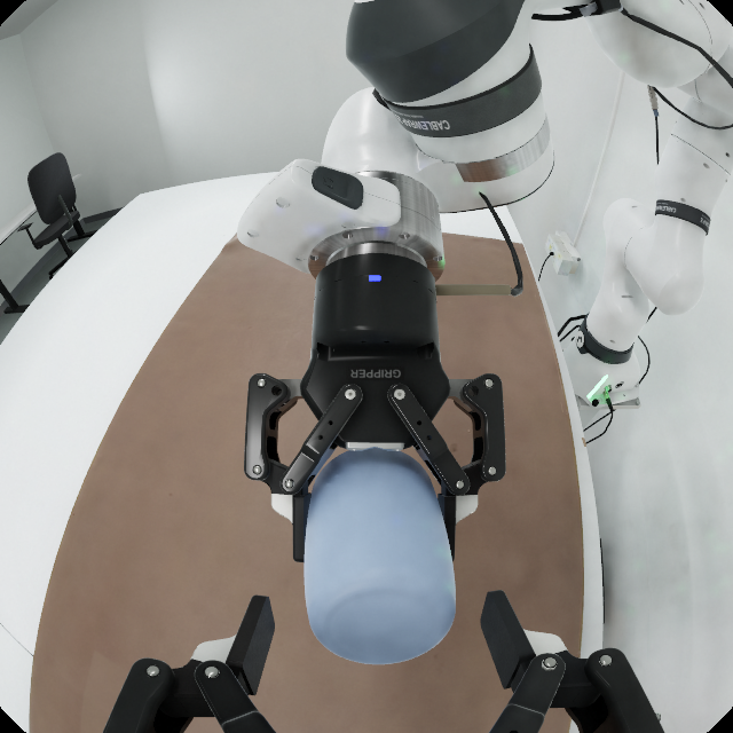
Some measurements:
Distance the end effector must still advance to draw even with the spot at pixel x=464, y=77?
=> Still 1.9 centimeters.
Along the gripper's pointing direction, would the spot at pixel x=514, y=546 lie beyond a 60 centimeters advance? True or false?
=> false
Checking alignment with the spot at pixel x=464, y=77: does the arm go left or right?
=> The answer is right.
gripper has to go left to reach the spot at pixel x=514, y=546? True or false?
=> false
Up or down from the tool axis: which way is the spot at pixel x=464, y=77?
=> For pointing at the spot at pixel x=464, y=77, the required vertical shift in the gripper's own frame is up.
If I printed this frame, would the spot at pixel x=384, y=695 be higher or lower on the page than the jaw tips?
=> The spot at pixel x=384, y=695 is lower in the frame.
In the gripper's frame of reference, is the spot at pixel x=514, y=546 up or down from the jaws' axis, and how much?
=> In the end effector's frame, the vertical correction needed to align with the spot at pixel x=514, y=546 is 16.9 centimeters down.
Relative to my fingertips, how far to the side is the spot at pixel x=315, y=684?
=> For the spot at pixel x=315, y=684: 6.6 centimeters to the left.
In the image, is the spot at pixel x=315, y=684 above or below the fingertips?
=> In the image, the spot at pixel x=315, y=684 is below the fingertips.
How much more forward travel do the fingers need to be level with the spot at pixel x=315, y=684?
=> The spot at pixel x=315, y=684: 13.0 centimeters.
